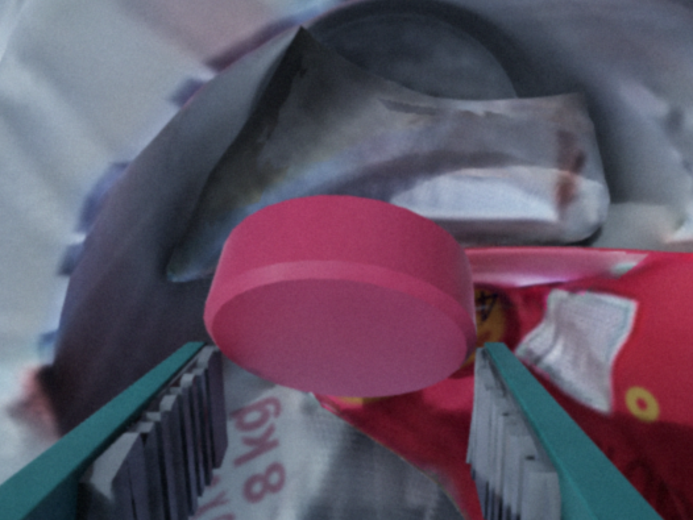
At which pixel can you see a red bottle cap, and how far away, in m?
(272,304), 0.083 m

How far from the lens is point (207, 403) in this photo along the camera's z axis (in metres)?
0.095

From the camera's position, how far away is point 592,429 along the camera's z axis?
0.541ft

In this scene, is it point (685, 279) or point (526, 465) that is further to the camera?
point (685, 279)

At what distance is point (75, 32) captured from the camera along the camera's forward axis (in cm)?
7.1

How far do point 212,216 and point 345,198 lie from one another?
9.1cm

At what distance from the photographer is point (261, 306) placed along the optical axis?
8.3cm

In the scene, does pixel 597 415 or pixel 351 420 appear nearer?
pixel 597 415

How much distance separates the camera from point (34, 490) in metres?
0.056

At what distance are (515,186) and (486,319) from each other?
0.260ft

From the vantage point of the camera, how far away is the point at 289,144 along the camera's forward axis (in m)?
0.157

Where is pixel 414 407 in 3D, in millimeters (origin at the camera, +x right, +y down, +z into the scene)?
(29, 62, 200)

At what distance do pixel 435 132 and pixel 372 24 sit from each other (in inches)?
3.07

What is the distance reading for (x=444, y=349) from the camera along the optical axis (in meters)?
0.090

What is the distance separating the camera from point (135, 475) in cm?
6.6

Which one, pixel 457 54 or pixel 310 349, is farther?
pixel 457 54

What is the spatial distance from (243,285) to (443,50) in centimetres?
15.2

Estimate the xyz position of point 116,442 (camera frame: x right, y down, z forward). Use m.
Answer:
(-0.030, 0.024, 0.066)
